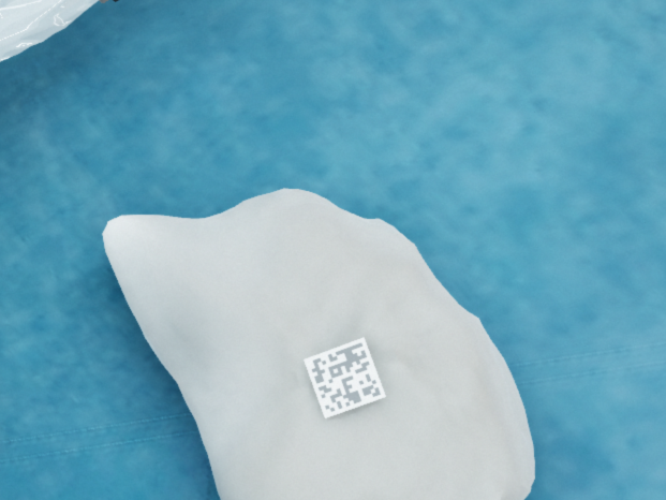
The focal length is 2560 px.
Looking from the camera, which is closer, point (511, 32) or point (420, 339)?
point (420, 339)

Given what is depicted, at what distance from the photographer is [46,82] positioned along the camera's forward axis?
1387 mm

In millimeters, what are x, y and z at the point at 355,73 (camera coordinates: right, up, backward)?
(12, 96, -1388)

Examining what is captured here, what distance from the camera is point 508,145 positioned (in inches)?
54.25

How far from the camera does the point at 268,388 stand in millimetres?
1259

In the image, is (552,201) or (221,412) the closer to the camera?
(221,412)

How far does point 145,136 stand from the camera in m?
1.38

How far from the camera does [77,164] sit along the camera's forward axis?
1.38 metres

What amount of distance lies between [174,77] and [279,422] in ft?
0.76

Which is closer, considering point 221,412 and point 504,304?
point 221,412

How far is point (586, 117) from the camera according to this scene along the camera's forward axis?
1.38 m

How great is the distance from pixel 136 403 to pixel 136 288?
3.20 inches

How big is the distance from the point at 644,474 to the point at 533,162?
0.18m

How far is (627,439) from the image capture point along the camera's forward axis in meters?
1.34

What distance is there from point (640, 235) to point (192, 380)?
0.853ft

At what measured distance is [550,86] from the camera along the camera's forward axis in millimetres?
1386

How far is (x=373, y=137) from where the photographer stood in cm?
137.9

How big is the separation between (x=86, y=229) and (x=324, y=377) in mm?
190

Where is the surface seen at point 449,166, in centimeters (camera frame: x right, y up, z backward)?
(6.3, 4.5, -137.5)

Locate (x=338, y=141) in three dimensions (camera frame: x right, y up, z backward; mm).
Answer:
(3, 59, -1379)

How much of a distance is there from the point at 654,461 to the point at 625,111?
0.19 metres
